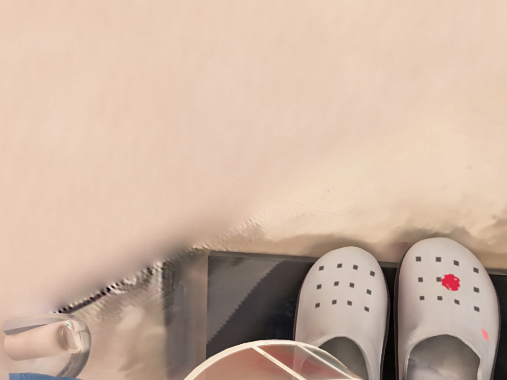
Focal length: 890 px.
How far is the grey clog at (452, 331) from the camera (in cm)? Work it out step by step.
Real span ≈ 11.1 cm
Edge pixels: (394, 331), (500, 331)
Apparent span = 500 - 394 = 106 px
Depth = focal length · real span / apparent span = 890 · 11.1 / 106 = 93.2 cm
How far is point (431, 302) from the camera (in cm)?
94.7
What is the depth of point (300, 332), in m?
0.965
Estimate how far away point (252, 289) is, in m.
1.049
